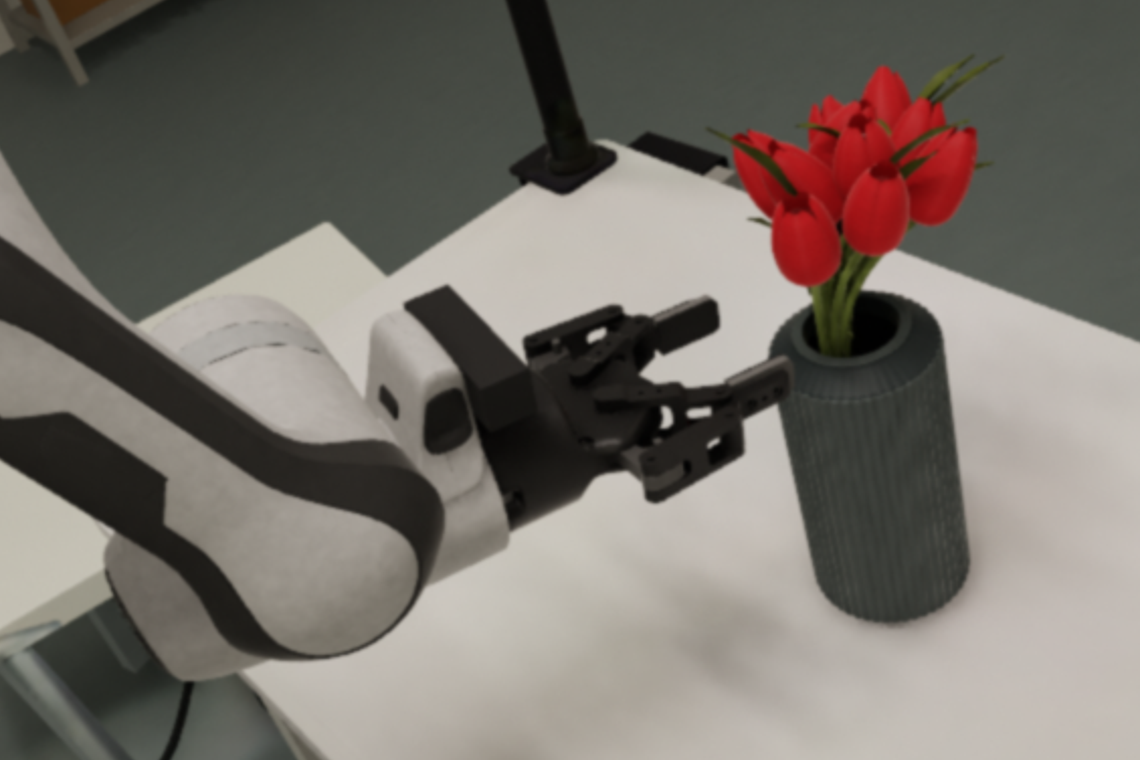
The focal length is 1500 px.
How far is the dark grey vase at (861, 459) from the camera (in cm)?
84.0
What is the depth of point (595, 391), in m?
0.755
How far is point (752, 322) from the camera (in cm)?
116.7
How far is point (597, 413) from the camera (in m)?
0.754
